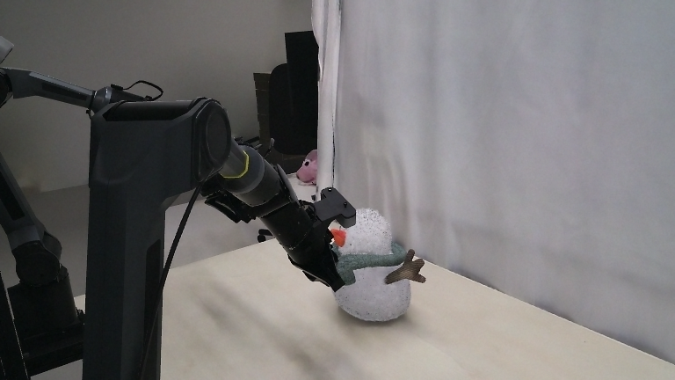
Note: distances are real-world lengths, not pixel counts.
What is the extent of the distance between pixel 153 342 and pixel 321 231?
387 mm

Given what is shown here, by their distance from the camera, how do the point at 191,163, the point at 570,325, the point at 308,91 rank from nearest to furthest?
the point at 191,163 → the point at 570,325 → the point at 308,91

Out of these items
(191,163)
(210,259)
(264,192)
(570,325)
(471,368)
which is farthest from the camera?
(210,259)

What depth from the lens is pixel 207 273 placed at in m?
1.202

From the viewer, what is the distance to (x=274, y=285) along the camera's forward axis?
44.15 inches

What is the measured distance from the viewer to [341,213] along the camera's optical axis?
75.7 centimetres

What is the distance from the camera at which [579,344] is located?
0.852m

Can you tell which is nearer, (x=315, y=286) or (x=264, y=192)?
(x=264, y=192)

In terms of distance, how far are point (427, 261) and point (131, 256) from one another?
903 millimetres

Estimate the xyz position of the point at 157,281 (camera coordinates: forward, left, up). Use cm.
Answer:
(39.7, 13.6, -6.9)

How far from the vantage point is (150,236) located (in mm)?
388

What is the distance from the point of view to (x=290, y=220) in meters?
0.701

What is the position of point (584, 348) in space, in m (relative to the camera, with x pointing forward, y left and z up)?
(0.839, -0.397, -0.255)

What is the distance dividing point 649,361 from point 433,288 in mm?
393

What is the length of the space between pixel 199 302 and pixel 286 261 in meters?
0.242

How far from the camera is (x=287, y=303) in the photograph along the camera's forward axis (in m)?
1.039

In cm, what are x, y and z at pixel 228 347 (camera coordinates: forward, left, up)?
(90.0, 18.8, -27.2)

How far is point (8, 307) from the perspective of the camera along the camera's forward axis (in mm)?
569

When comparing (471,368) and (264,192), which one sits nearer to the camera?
(264,192)

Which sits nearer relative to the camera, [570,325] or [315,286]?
[570,325]

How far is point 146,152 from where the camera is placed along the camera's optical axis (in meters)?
0.382

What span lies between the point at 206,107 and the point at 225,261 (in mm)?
890

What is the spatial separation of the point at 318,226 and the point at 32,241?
0.458 m
